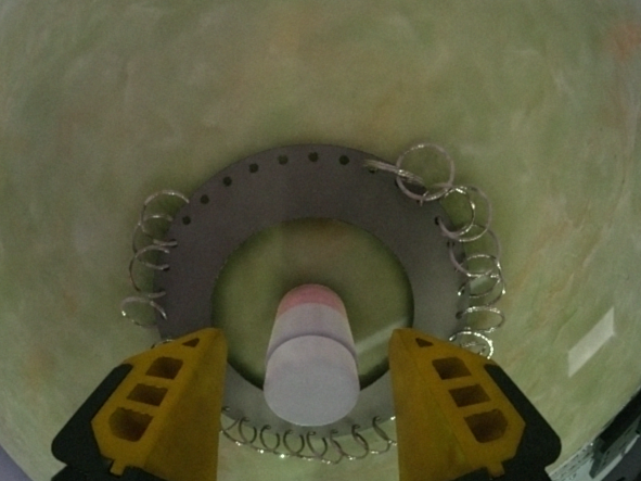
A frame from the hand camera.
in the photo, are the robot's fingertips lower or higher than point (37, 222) lower
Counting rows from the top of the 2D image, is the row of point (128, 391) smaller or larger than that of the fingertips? larger
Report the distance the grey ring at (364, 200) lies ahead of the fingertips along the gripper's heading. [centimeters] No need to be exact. 3 centimeters
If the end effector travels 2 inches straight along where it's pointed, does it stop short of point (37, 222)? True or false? false
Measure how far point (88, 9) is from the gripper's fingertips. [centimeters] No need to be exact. 20 centimeters
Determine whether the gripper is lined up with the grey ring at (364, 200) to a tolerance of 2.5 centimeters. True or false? false
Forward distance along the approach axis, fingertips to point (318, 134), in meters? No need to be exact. 0.05 meters
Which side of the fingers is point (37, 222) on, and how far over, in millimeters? left 152 millimeters
